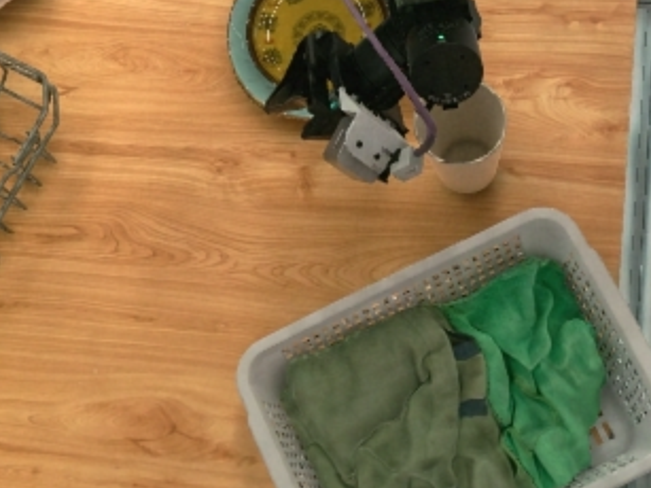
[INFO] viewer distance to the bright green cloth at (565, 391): 1.42 m
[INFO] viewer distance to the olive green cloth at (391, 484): 1.40 m
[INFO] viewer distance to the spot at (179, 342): 1.52 m
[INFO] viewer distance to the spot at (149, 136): 1.59 m
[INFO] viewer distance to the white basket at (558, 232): 1.41 m
